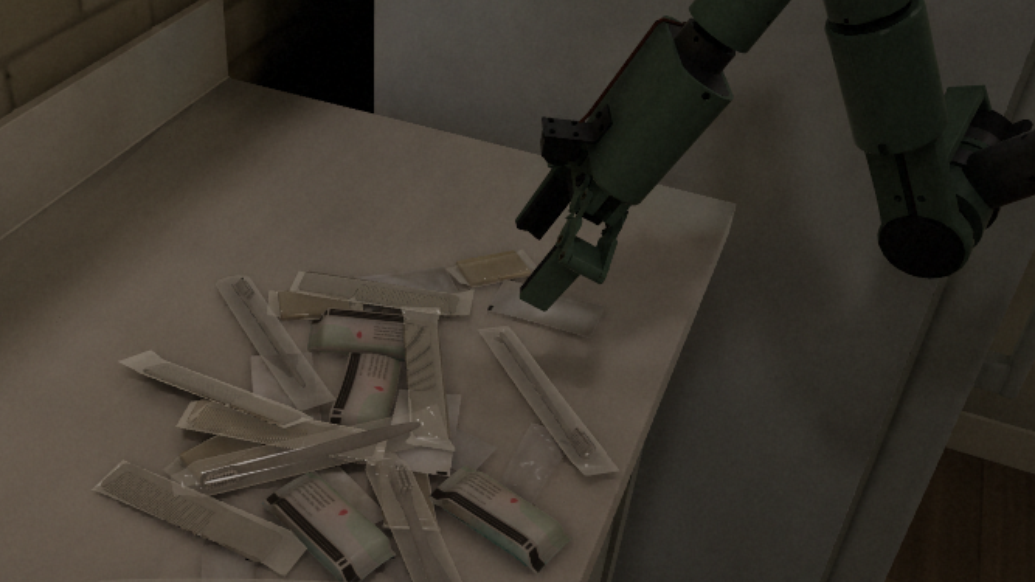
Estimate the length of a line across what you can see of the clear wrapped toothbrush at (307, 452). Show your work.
Actual size ≈ 19.6 cm
Endpoints: (171, 484), (443, 422)
Size in the image = sqrt((443 - 171)^2 + (484 - 422)^2) = 279 px
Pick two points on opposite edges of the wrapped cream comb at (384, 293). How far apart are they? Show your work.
Actual size ≈ 15.5 cm
Endpoints: (293, 283), (471, 303)
Size in the image = sqrt((471 - 293)^2 + (303 - 283)^2) = 179 px
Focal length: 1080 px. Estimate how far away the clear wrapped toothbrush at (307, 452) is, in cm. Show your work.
Distance = focal length * actual size / size in the image = 1080 * 19.6 / 279 = 75.9 cm
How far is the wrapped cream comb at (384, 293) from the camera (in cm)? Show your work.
Distance = focal length * actual size / size in the image = 1080 * 15.5 / 179 = 93.5 cm
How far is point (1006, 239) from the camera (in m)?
1.034
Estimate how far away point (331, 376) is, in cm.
86.0
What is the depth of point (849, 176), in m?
1.067
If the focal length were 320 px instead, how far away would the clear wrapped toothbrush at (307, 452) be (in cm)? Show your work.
Distance = focal length * actual size / size in the image = 320 * 19.6 / 279 = 22.5 cm
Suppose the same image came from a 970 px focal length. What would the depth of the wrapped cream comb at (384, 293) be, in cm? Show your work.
Distance = focal length * actual size / size in the image = 970 * 15.5 / 179 = 84.0 cm
